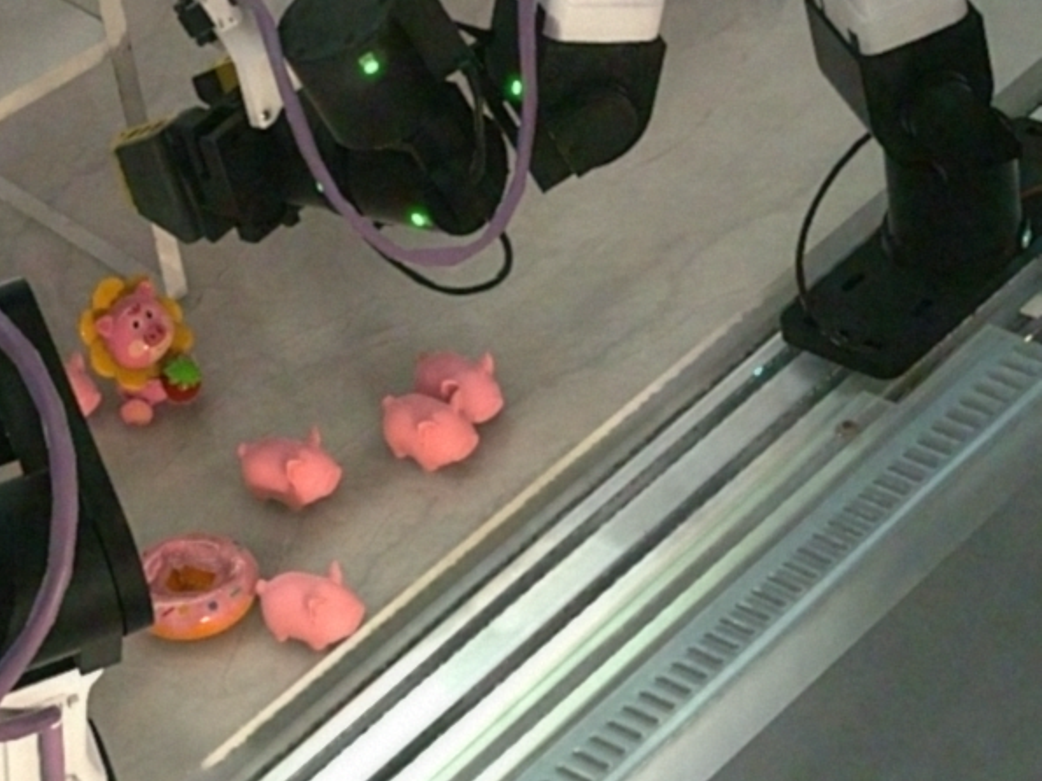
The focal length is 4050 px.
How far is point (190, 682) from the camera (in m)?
1.81
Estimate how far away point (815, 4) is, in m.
1.88
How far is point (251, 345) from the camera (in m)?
2.00
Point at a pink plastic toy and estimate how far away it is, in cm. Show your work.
Pixel: (288, 473)
Opposite edges: (247, 483), (332, 459)
Span in pixels = sqrt((332 - 247)^2 + (483 - 459)^2) = 88 px
Real span: about 4.2 cm
Distance = focal length * real span / span in pixels = 4050 * 4.2 / 88 = 193.3 cm
